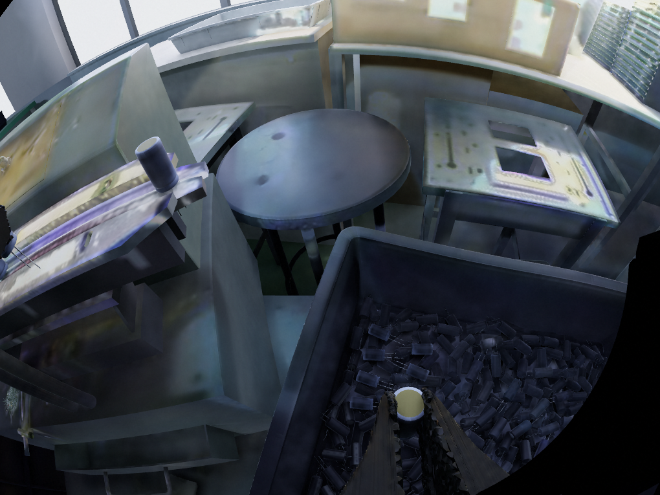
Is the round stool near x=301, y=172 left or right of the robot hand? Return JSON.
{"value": "left"}
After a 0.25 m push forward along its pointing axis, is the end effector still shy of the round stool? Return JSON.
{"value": true}
